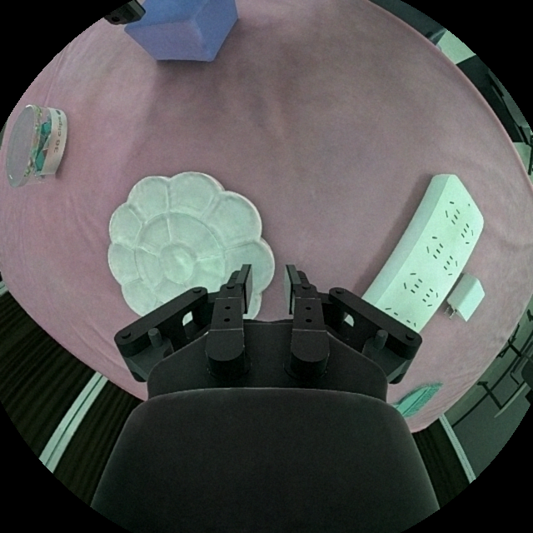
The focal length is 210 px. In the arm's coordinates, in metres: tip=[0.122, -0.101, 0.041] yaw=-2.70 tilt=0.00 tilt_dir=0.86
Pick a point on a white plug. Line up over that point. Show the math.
White plug: at (470, 288)
Where the gripper would land: (268, 267)
Gap right in the image ≈ 0.264 m
Gap up in the image ≈ -0.023 m
Image right, in the arm's axes = (cos(yaw), sin(yaw)) = (cos(-2.70), sin(-2.70)) = (-0.904, -0.427)
Image up, in the arm's axes = (-sin(yaw), cos(yaw)) = (0.427, -0.904)
Move = gap right × image right + gap up × image up = 0.264 × (-0.904, -0.427) + (-0.023) × (0.427, -0.904) = (-0.248, -0.092) m
Goal = tip + move = (0.122, -0.101) + (-0.248, -0.092) = (-0.126, -0.193) m
Length of the move = √((-0.248)² + (-0.092)²) = 0.265 m
Lined up to begin with (within 0.02 m)? 0.265 ≥ 0.02, so no
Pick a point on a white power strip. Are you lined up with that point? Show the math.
White power strip: at (401, 280)
Where the gripper would land: (268, 267)
Gap right in the image ≈ 0.125 m
Gap up in the image ≈ -0.006 m
Image right, in the arm's axes = (cos(yaw), sin(yaw)) = (cos(-2.70), sin(-2.70)) = (-0.904, -0.427)
Image up, in the arm's axes = (-sin(yaw), cos(yaw)) = (0.427, -0.904)
Move = gap right × image right + gap up × image up = 0.125 × (-0.904, -0.427) + (-0.006) × (0.427, -0.904) = (-0.116, -0.048) m
Goal = tip + move = (0.122, -0.101) + (-0.116, -0.048) = (0.006, -0.149) m
Length of the move = √((-0.116)² + (-0.048)²) = 0.126 m
Lined up (within 0.02 m)? 0.126 ≥ 0.02, so no
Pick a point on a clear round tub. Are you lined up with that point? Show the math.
Clear round tub: at (53, 171)
Where the gripper would land: (268, 267)
Gap right in the image ≈ -0.283 m
Gap up in the image ≈ 0.128 m
Image right, in the arm's axes = (cos(yaw), sin(yaw)) = (cos(-2.70), sin(-2.70)) = (-0.904, -0.427)
Image up, in the arm's axes = (-sin(yaw), cos(yaw)) = (0.427, -0.904)
Move = gap right × image right + gap up × image up = -0.283 × (-0.904, -0.427) + 0.128 × (0.427, -0.904) = (0.310, 0.005) m
Goal = tip + move = (0.122, -0.101) + (0.310, 0.005) = (0.432, -0.096) m
Length of the move = √(0.310² + 0.005²) = 0.310 m
Lined up (within 0.02 m)? 0.310 ≥ 0.02, so no
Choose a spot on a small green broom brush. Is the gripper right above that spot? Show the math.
Small green broom brush: at (425, 392)
Where the gripper would land: (268, 267)
Gap right in the image ≈ 0.319 m
Gap up in the image ≈ -0.268 m
Image right, in the arm's axes = (cos(yaw), sin(yaw)) = (cos(-2.70), sin(-2.70)) = (-0.904, -0.427)
Image up, in the arm's axes = (-sin(yaw), cos(yaw)) = (0.427, -0.904)
Move = gap right × image right + gap up × image up = 0.319 × (-0.904, -0.427) + (-0.268) × (0.427, -0.904) = (-0.403, 0.106) m
Goal = tip + move = (0.122, -0.101) + (-0.403, 0.106) = (-0.281, 0.005) m
Length of the move = √((-0.403)² + 0.106²) = 0.417 m
Lined up (within 0.02 m)? 0.417 ≥ 0.02, so no
